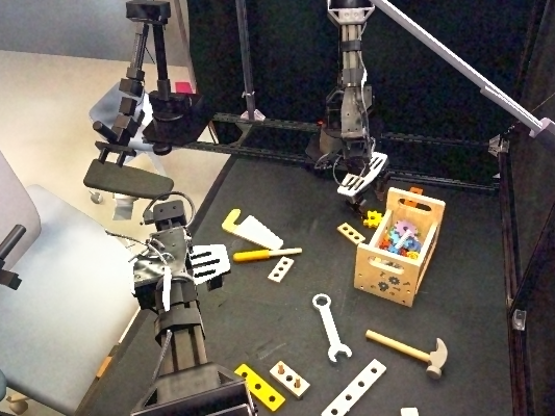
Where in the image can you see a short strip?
[280, 264]

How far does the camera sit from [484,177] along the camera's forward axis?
4.331 feet

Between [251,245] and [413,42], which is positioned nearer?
[251,245]

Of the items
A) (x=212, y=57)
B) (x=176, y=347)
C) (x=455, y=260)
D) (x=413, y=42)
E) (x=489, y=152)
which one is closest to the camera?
(x=176, y=347)

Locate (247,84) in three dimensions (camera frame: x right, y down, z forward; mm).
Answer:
(-89, -366, 1515)

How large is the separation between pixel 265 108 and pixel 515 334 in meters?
0.961

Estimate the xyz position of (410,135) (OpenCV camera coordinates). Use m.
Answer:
(0.392, -0.213, 1.486)

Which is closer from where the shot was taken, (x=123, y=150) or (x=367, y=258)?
(x=367, y=258)

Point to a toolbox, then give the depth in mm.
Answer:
[371,274], 1044 mm

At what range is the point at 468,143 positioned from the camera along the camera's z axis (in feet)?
4.715

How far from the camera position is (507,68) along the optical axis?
50.72 inches

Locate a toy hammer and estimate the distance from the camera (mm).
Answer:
(435, 369), 913 mm

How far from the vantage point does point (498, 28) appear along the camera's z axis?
4.030 ft

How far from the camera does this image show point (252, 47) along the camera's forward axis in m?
1.464

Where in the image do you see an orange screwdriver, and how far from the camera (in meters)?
(263, 253), 1.162 meters

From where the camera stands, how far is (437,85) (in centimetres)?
136.5

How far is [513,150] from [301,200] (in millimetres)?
574

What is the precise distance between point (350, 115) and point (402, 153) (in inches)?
16.98

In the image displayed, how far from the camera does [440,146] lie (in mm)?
1466

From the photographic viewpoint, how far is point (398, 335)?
39.45 inches

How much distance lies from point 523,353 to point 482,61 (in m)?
0.734
